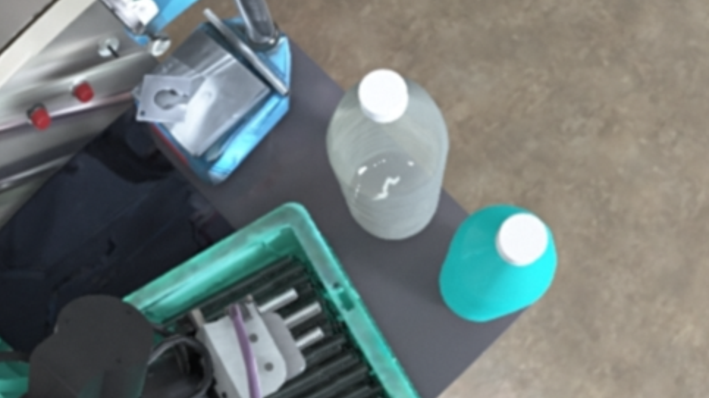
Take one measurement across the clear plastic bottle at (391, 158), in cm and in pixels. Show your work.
Real span ≈ 8.8 cm
Endpoints: (330, 163), (447, 154)
Apparent span = √((447 - 330)² + (163 - 154)²) = 117 px
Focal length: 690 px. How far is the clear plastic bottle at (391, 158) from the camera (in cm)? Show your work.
Depth = focal length · real span / apparent span = 690 · 8.8 / 117 = 51.9 cm
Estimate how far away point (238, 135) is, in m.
0.712
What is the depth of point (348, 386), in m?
0.605
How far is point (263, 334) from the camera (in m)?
0.412
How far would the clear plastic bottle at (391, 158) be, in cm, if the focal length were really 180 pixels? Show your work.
Depth = focal length · real span / apparent span = 180 · 8.8 / 117 = 13.5 cm
